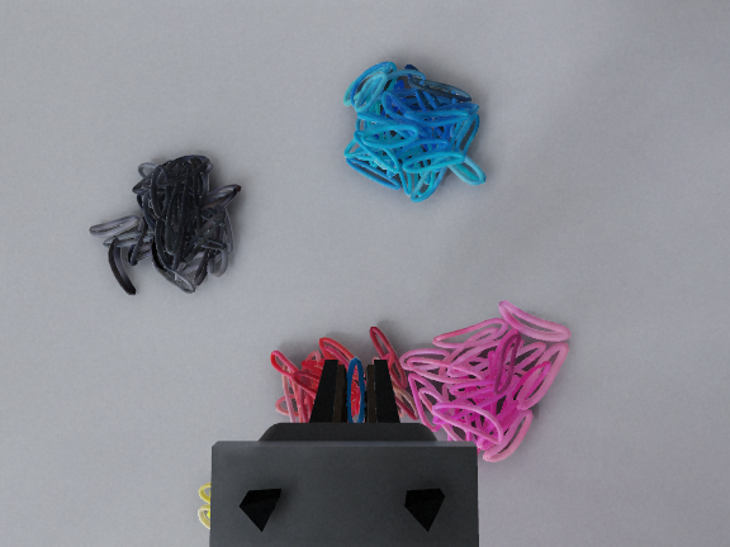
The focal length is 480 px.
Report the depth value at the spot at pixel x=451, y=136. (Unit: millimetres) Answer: Roughly 186 mm.
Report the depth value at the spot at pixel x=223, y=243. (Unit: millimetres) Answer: Roughly 200 mm.
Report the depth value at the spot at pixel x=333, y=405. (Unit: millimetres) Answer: Roughly 126 mm.
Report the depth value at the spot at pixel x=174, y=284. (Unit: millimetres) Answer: Roughly 207 mm.
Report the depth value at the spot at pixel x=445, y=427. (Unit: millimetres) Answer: Roughly 175 mm.
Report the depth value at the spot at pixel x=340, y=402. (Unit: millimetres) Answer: Roughly 129 mm.
